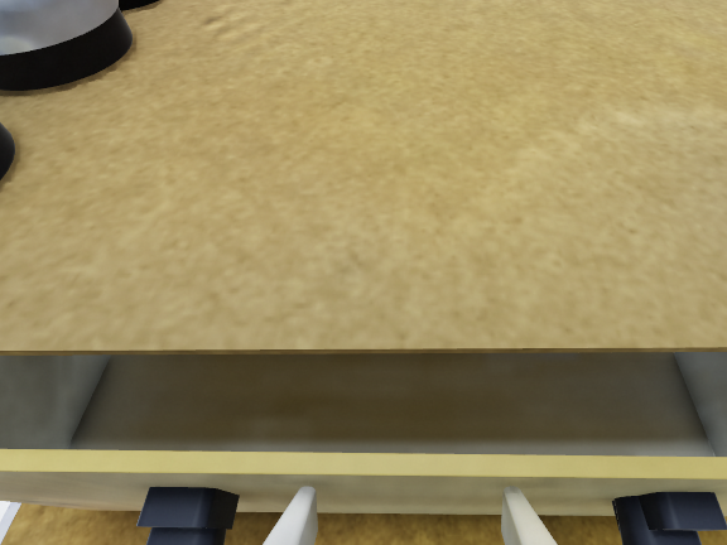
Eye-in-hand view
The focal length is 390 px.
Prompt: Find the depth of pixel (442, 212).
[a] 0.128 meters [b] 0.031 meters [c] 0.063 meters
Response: a

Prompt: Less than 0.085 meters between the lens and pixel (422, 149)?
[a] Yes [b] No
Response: b

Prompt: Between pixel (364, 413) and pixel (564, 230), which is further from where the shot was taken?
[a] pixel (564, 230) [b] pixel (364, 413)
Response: b

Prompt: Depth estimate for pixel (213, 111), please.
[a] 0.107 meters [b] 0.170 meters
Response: b

